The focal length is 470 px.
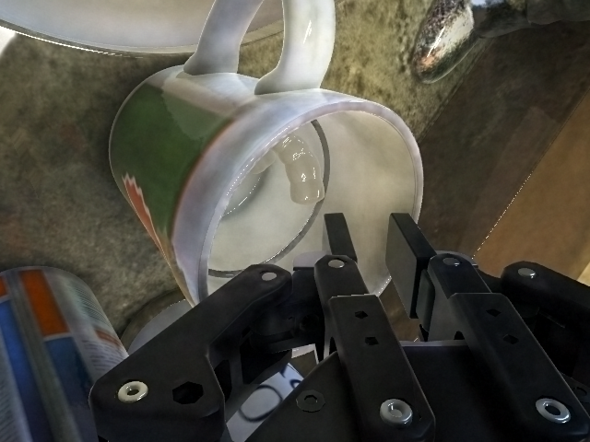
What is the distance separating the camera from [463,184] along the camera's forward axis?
0.995 feet

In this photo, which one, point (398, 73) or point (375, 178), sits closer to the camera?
point (375, 178)

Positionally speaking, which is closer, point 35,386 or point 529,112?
point 35,386

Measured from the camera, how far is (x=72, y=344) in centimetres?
16.6

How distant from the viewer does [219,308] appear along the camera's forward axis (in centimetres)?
10.9

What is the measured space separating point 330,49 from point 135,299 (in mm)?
172

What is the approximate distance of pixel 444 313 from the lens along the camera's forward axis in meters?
0.117

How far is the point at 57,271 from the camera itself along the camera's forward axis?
0.688 ft

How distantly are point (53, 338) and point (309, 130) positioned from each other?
12.7cm

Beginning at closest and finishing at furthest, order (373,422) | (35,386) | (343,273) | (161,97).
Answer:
(373,422)
(343,273)
(35,386)
(161,97)

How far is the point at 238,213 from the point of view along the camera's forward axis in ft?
0.771

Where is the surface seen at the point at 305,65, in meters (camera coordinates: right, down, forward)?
(0.003, -0.045, 0.135)

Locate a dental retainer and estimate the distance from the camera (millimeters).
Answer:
(301,188), 203 millimeters

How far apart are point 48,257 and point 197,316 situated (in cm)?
13.7

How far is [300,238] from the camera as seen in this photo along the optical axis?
0.695 feet

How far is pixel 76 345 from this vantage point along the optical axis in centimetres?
16.6

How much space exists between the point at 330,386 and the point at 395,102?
0.248 metres

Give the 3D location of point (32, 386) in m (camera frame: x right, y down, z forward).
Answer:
(-0.082, 0.052, 0.147)
